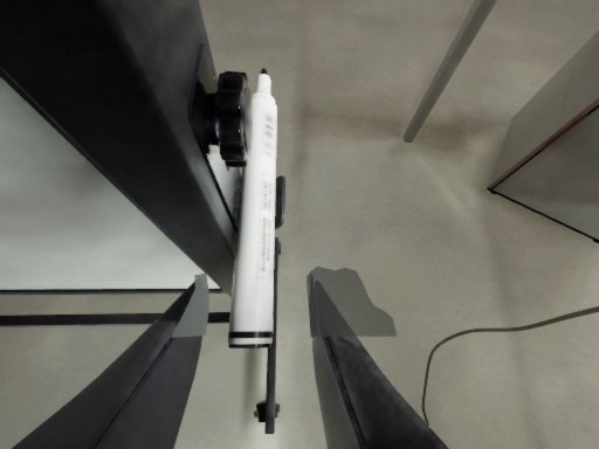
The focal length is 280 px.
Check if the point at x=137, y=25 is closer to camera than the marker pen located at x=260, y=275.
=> yes
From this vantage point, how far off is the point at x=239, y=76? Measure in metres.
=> 0.067 m
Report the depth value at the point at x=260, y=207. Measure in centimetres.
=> 11.3 cm
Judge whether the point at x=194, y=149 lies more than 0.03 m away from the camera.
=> yes
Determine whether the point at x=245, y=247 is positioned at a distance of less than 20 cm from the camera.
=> yes
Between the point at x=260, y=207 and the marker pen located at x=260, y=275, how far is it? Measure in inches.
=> 1.1 in
